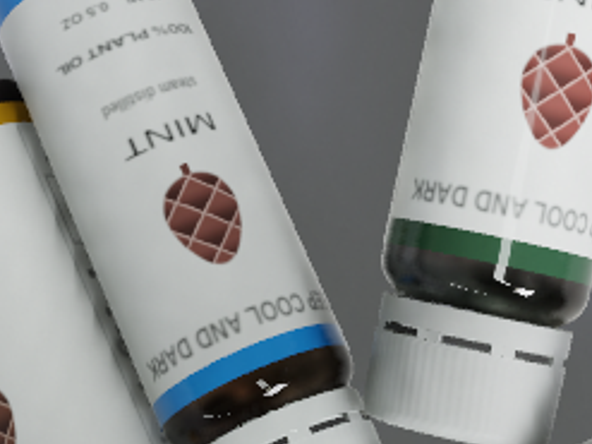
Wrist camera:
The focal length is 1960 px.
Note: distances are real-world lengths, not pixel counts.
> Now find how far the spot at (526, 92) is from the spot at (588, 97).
7 millimetres
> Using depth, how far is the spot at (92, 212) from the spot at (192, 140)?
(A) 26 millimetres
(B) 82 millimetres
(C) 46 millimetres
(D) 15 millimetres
D
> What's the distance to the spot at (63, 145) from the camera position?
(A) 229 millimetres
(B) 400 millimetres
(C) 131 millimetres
A
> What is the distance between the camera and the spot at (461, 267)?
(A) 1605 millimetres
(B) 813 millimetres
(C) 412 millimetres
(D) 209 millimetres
D
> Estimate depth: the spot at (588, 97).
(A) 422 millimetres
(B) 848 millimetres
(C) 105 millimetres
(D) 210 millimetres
D
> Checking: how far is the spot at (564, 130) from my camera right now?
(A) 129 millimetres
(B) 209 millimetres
B
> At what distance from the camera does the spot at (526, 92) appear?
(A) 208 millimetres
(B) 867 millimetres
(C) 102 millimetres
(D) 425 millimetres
A
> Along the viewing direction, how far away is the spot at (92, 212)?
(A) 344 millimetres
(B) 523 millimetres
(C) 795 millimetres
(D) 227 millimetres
D
